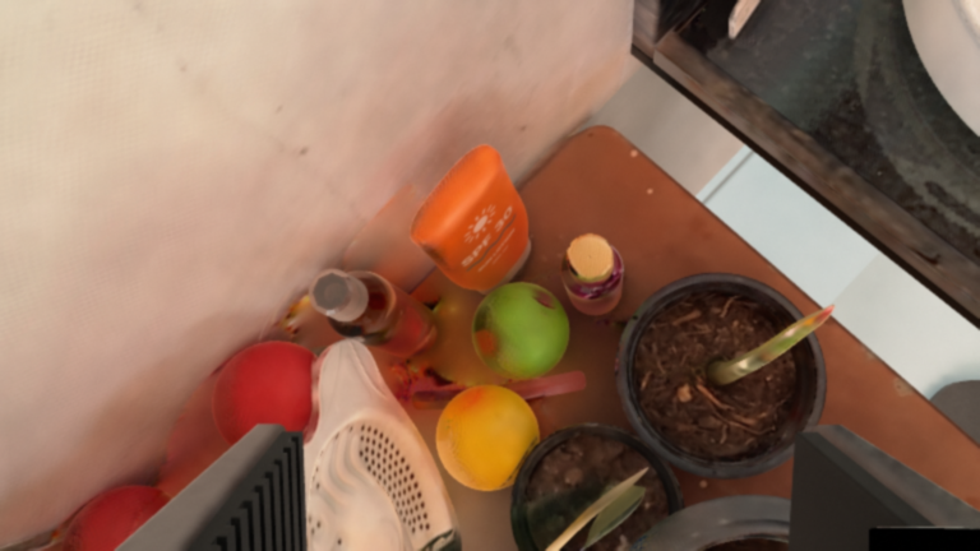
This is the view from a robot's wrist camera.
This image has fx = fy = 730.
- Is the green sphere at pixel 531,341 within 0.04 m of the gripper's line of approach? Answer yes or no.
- No.
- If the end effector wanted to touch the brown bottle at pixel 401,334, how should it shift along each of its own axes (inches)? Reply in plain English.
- The hand-frame displacement from the fingertips to the brown bottle at pixel 401,334 is 3 in to the left, 2 in down and 14 in forward.
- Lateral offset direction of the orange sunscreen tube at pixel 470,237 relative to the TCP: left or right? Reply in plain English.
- The orange sunscreen tube at pixel 470,237 is positioned to the gripper's left.
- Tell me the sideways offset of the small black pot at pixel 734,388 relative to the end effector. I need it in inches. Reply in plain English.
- The lateral move that lines the hand up with the small black pot at pixel 734,388 is 6 in to the right.
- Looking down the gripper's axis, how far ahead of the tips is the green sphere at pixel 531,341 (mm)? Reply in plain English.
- Along where the gripper points, the separation between its tips and the green sphere at pixel 531,341 is 363 mm.
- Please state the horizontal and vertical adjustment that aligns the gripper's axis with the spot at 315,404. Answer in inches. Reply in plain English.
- To line the gripper up with the spot at 315,404 in its own frame, it should move 4 in to the left and 3 in down.
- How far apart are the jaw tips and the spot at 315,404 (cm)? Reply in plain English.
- The Euclidean distance from the gripper fingertips to the spot at 315,404 is 31 cm.
